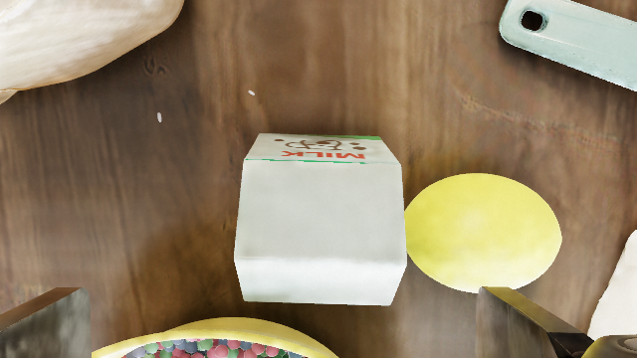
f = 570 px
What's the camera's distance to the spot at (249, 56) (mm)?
About 229 millimetres
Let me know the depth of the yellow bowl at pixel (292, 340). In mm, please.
About 203 millimetres
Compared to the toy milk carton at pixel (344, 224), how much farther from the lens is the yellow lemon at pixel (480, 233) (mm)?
About 27 millimetres
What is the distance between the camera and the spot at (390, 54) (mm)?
About 229 millimetres
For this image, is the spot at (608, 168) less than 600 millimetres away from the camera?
Yes
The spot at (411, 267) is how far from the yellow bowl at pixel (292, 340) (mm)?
About 73 millimetres
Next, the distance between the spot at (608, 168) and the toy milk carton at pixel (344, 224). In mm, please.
About 134 millimetres
